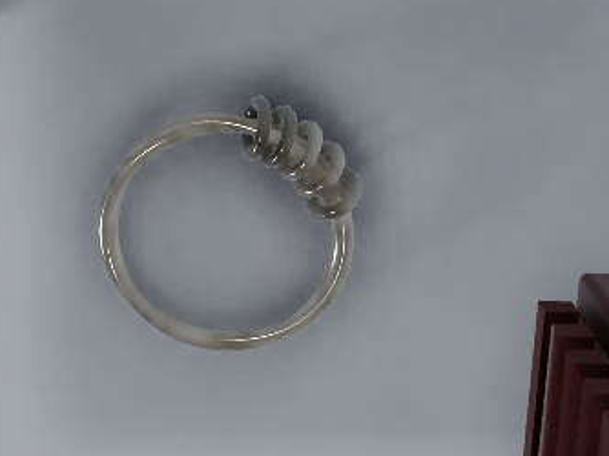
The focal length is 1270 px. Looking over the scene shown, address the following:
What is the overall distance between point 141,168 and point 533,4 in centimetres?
3.8

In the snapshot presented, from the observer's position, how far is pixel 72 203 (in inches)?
4.57

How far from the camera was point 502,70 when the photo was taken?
11.4 centimetres

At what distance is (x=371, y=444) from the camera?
12.4cm

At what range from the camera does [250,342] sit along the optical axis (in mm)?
117

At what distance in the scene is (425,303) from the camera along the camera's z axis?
4.71 inches

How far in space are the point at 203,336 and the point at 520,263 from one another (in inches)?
1.19

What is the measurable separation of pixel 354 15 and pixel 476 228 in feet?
0.074

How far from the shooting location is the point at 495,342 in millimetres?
121

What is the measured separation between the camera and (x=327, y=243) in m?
0.118

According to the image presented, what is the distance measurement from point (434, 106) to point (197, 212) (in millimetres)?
23

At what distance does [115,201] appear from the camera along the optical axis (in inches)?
4.44

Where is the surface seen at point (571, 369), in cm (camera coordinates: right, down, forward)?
(1.4, 0.7, 6.7)

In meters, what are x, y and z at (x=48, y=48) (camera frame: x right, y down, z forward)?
(-0.023, -0.016, 0.112)

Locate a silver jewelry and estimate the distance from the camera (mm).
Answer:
(263, 137), 107 mm
